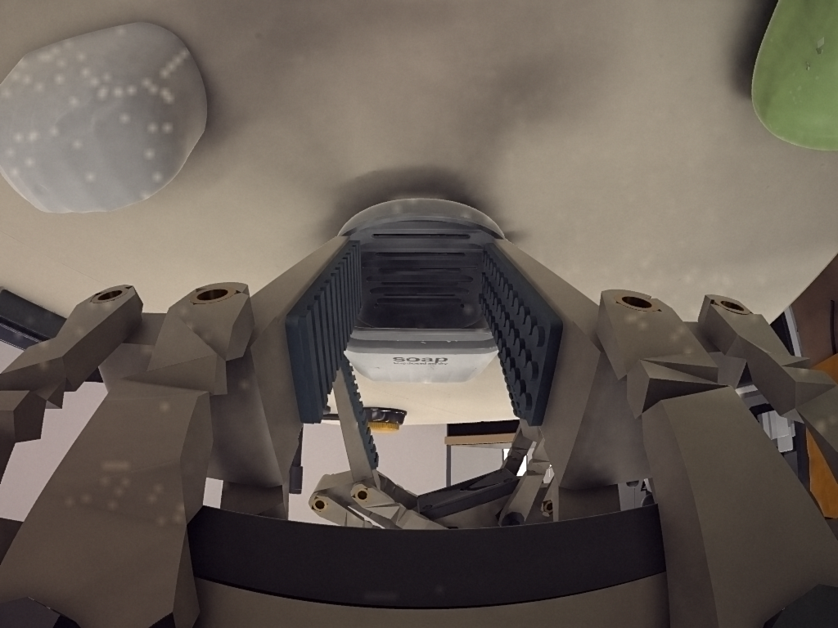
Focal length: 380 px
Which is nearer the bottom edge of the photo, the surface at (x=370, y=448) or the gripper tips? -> the surface at (x=370, y=448)
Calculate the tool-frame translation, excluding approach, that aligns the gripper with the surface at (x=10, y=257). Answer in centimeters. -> left by 24.9, up by 1.1
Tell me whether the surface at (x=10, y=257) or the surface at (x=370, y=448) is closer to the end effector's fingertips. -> surface at (x=370, y=448)
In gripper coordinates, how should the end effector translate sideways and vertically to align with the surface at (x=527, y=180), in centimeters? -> right by 3.2, up by 2.6
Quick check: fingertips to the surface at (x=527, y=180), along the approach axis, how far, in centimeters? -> 1.2
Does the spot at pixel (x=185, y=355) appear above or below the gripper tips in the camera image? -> below
